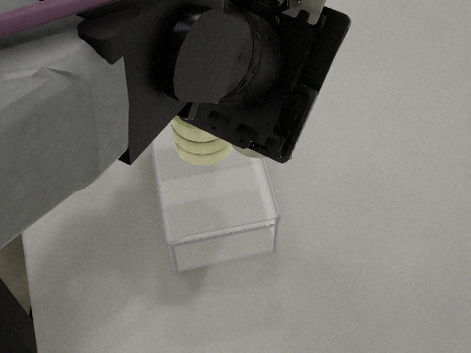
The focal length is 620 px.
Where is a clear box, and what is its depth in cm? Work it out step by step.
Pixel: (267, 241)
Edge pixels: (171, 259), (277, 238)
Size in pixels = √((277 - 171)² + (259 - 238)²) = 108 px
Actual size ≈ 9.8 cm
Depth = focal length · actual size / size in pixels = 620 · 9.8 / 108 = 56.3 cm
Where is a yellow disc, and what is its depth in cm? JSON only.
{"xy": [228, 149], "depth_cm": 58.6}
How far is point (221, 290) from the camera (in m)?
0.572
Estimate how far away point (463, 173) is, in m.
0.655
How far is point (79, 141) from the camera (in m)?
0.182
